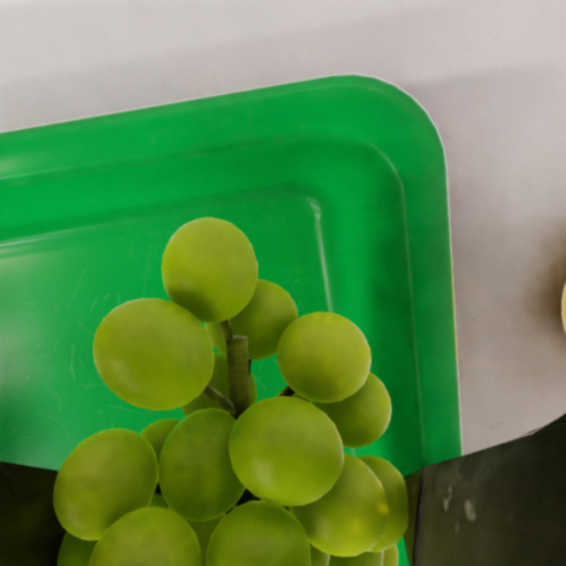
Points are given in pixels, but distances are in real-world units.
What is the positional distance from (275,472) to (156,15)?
0.165 meters

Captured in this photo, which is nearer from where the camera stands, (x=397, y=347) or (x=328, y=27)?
(x=397, y=347)

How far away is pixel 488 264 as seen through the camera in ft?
0.606

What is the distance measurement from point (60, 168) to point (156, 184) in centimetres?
3.2

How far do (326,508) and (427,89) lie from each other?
151 millimetres

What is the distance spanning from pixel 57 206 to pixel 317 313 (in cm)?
11.1

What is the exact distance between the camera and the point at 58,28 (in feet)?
0.545

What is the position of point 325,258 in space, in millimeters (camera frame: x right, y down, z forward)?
(17, -10, 181)

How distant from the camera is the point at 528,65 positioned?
0.164 metres

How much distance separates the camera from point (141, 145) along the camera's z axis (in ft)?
0.367

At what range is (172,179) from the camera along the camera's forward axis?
138mm

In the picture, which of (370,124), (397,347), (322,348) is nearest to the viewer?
(322,348)

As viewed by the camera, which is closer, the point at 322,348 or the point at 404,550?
the point at 322,348

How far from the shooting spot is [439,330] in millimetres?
122

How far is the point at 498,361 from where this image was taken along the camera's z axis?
0.643 ft

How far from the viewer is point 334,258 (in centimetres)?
17.9

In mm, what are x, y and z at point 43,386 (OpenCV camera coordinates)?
(-108, 47, 202)
